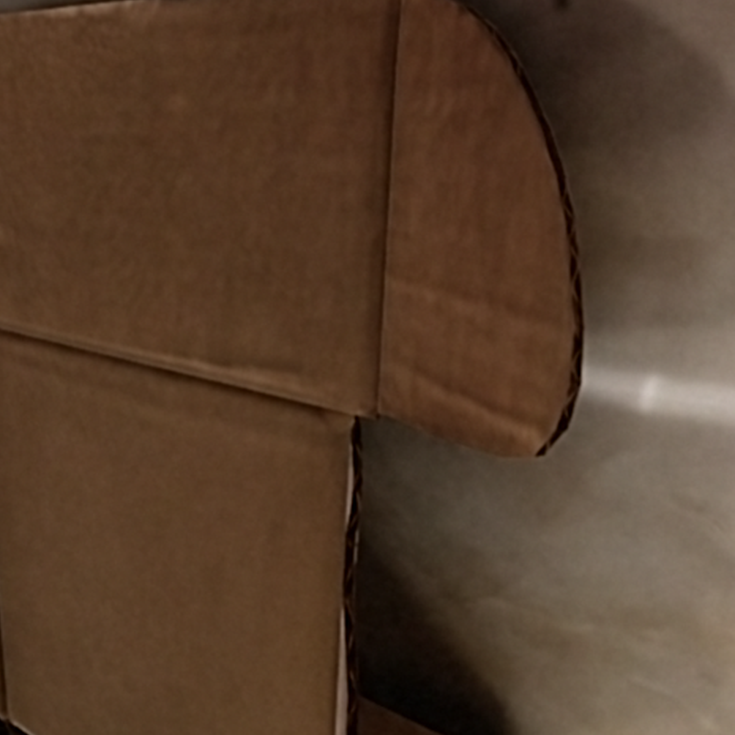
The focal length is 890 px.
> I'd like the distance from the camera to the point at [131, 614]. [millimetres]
173
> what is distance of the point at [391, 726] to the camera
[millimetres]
210
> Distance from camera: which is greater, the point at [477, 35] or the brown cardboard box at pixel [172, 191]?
brown cardboard box at pixel [172, 191]
